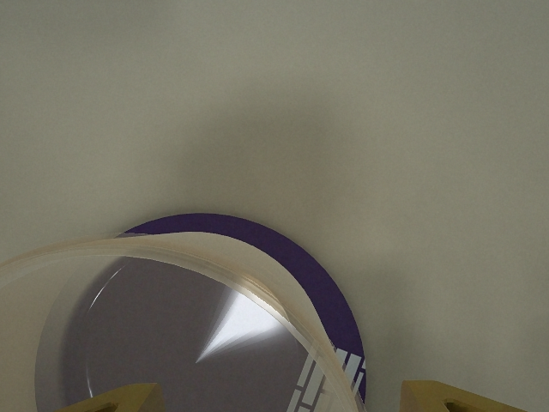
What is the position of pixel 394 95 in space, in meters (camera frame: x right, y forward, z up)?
(0.044, 0.205, 0.041)

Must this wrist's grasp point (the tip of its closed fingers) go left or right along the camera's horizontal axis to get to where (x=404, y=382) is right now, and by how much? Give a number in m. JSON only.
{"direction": "right", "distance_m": 0.020}

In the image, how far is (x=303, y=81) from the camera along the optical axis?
0.205m

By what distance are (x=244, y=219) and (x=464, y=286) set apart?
0.274ft

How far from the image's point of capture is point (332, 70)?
205 millimetres

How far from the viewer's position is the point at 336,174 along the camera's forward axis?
8.03 inches

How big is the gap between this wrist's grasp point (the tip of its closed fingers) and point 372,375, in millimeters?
116

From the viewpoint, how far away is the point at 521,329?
202mm

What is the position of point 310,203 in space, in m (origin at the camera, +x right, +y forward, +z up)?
(0.013, 0.204, 0.001)

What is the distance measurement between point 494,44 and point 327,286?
0.355 feet

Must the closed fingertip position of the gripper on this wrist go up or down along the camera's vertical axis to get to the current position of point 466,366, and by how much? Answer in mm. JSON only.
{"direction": "down", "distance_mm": 24}

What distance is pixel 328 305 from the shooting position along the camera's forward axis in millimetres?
200

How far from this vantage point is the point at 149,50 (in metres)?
0.206

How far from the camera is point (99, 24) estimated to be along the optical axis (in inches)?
8.11

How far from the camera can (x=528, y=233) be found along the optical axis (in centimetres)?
20.3

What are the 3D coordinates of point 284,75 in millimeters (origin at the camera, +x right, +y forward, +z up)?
(4, 205, 48)

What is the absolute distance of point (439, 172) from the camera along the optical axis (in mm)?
204

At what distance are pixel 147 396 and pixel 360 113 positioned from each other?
0.471 feet

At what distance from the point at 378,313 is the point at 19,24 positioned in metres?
0.170

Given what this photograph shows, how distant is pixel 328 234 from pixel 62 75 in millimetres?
115

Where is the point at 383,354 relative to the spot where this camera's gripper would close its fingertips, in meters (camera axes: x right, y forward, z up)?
(0.039, 0.107, -0.020)

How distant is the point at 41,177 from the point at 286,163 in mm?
90
